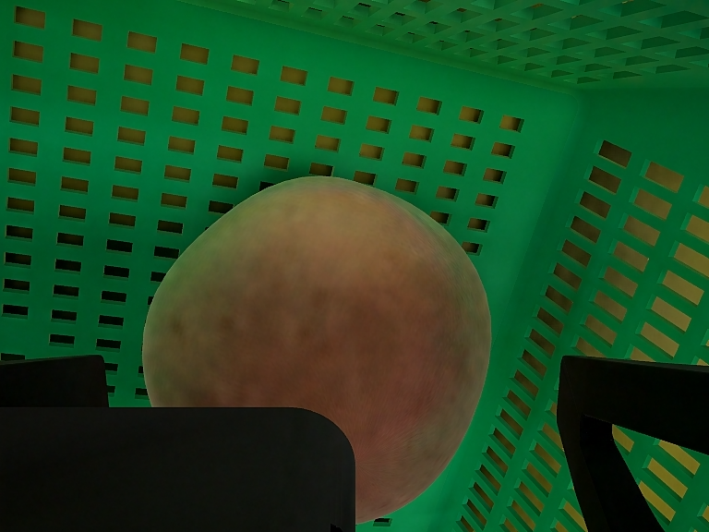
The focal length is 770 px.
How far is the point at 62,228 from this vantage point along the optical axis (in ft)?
0.64

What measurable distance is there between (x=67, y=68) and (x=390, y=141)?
0.08 metres

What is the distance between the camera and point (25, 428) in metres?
0.07

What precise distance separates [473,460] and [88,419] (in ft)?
0.65

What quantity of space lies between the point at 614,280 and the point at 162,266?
141 millimetres

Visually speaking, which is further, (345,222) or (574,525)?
(574,525)

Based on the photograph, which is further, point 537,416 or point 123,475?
point 537,416

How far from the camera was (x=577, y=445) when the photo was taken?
137mm

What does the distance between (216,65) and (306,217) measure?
57mm

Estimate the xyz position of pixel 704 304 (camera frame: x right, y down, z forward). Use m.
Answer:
(0.080, 0.009, 0.174)

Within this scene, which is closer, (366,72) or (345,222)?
(345,222)

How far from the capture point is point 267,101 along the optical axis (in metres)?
0.19

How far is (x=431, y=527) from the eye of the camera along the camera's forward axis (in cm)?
26.8

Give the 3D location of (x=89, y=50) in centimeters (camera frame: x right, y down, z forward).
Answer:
(-6.1, -4.9, 17.5)

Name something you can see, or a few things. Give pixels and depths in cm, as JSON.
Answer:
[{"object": "green plastic basket", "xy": [567, 77], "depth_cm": 18.6}]

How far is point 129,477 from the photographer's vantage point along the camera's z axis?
2.38 inches

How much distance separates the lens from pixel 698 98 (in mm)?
171

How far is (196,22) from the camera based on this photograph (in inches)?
6.96
